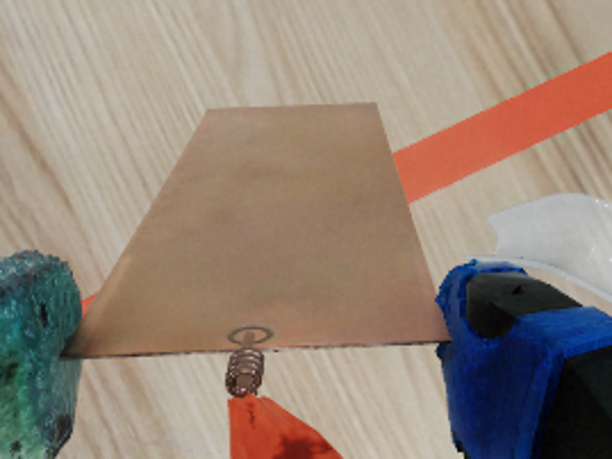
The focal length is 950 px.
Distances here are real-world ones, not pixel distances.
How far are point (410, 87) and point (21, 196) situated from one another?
15.2cm

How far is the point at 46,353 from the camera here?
0.10 m

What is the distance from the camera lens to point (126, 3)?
0.37 meters

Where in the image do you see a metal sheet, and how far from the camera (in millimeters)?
(285, 271), 130 millimeters

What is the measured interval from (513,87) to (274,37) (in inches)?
3.67

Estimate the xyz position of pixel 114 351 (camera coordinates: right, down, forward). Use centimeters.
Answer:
(-2.1, 1.4, 10.8)

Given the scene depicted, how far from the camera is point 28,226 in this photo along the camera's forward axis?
361 mm

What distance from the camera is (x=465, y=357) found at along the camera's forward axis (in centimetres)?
10.3

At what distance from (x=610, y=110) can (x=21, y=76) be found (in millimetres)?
224

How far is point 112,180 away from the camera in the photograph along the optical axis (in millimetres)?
362

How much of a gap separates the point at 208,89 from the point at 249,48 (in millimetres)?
22

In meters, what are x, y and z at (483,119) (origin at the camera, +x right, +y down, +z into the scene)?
(0.067, -0.042, 0.359)

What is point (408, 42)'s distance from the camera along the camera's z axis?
14.37 inches

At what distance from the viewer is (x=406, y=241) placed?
140 mm

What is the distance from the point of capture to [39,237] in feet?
1.18
